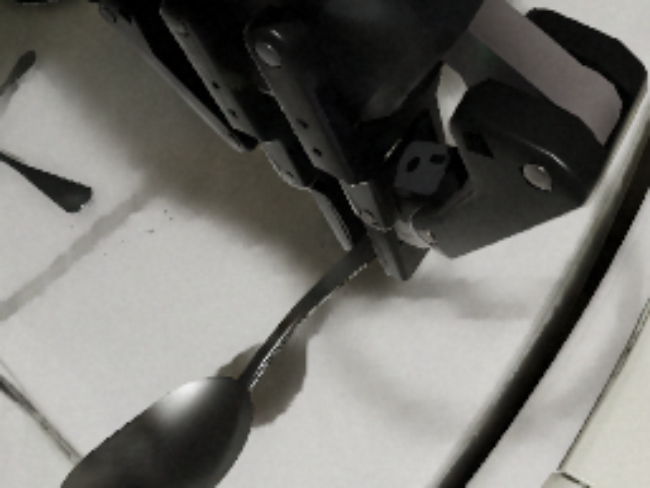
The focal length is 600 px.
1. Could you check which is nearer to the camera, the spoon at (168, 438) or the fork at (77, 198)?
spoon
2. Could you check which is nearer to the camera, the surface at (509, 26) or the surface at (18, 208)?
surface at (509, 26)
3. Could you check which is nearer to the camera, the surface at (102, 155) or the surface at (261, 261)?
surface at (261, 261)
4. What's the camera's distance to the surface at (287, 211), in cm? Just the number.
27.8
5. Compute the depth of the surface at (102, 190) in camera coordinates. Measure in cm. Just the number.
30.4
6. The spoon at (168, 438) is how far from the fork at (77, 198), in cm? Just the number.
18.3
